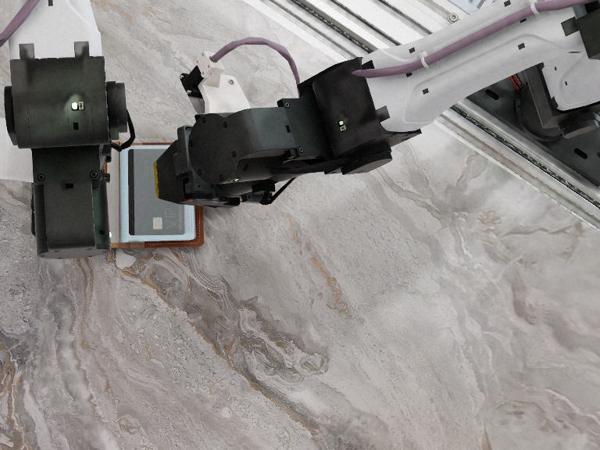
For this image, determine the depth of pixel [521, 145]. Depth: 49.3 in.
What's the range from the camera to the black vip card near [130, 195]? I'd say 46.0 in.
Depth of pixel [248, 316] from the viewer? It's roughly 46.4 in from the lens.
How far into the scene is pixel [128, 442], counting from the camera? Looks like 45.0 in.
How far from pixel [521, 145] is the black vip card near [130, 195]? I get 16.0 in.
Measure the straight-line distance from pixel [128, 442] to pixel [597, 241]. My estimate is 20.3 in.
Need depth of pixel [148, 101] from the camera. Looks like 47.4 in.
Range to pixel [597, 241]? Depth: 48.9 in.
